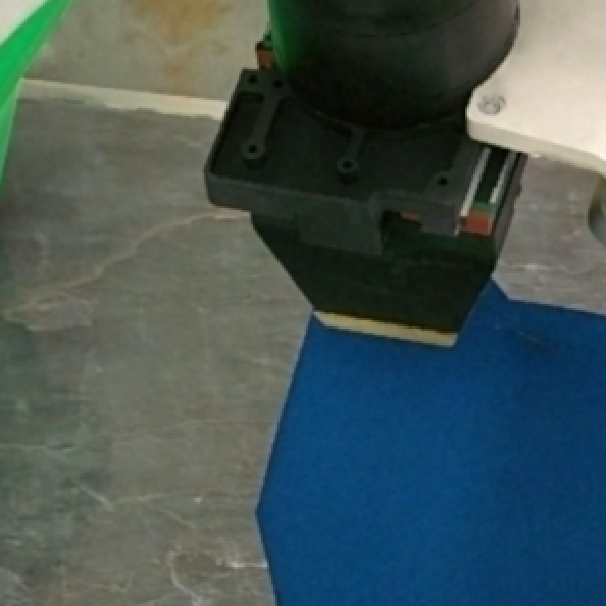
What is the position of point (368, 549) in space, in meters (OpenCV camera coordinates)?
(0.016, 0.062, 1.251)

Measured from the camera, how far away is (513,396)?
48.63 inches

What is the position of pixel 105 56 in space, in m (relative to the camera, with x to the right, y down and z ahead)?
(-0.064, -0.080, 1.612)

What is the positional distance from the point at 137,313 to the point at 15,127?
0.357 ft

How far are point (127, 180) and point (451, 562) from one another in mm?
337

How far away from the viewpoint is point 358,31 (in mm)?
1118

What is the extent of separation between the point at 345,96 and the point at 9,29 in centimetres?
21.3

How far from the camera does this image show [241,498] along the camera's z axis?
4.663 feet

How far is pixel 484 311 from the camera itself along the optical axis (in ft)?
4.035

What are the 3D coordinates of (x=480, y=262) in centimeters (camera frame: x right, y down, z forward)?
(4.1, -1.0, 116.7)

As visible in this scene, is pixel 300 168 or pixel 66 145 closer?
pixel 300 168

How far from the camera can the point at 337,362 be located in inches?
49.10

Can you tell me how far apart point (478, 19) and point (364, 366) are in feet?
0.475

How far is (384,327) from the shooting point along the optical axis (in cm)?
120.0

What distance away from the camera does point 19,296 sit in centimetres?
150.3

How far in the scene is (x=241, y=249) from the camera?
59.89 inches

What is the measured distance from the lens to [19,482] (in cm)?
142.9

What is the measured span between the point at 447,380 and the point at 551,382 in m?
0.027

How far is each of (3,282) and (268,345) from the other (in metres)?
0.087
